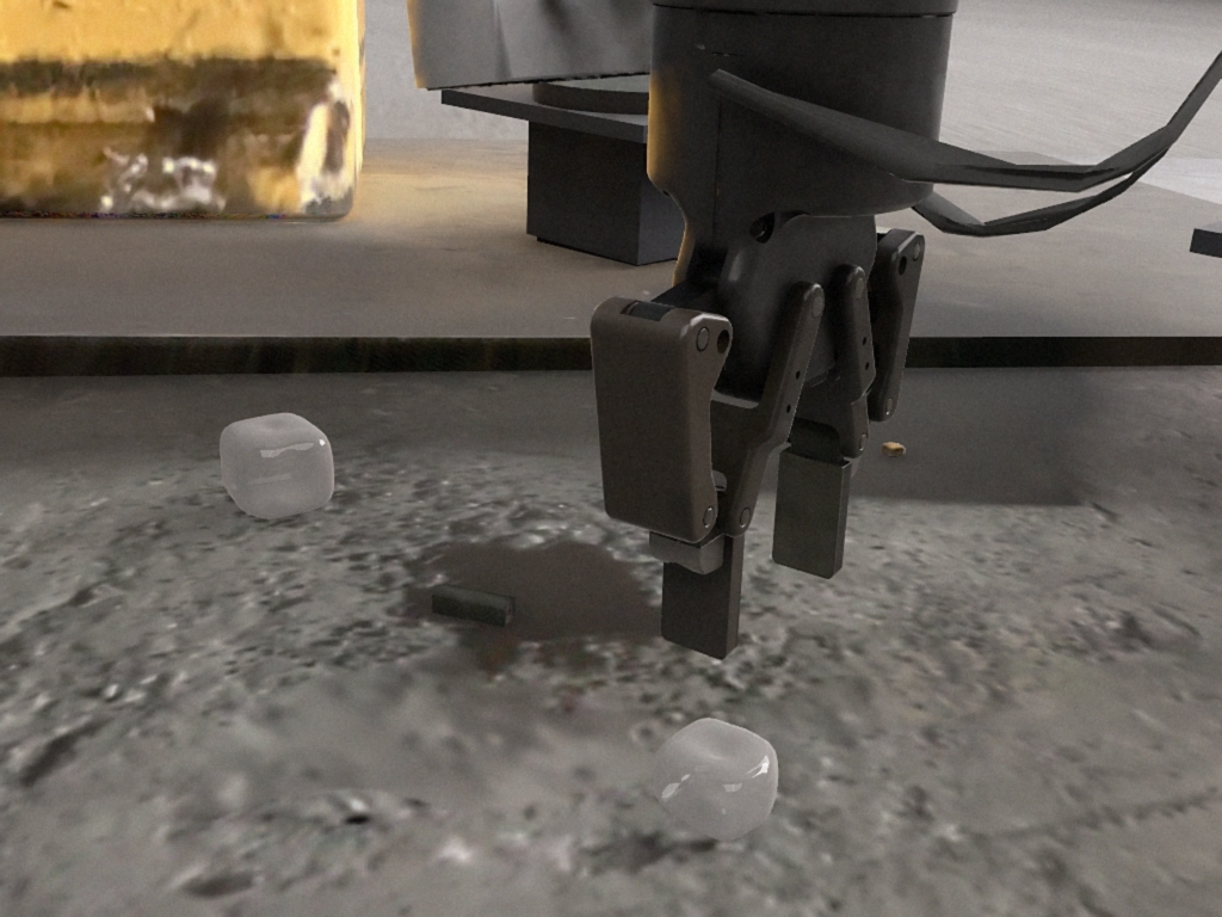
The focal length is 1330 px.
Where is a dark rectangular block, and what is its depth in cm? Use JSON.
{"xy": [505, 609], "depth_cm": 52.9}
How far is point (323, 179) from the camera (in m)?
1.124
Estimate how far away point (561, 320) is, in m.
0.866
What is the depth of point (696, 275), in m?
0.330
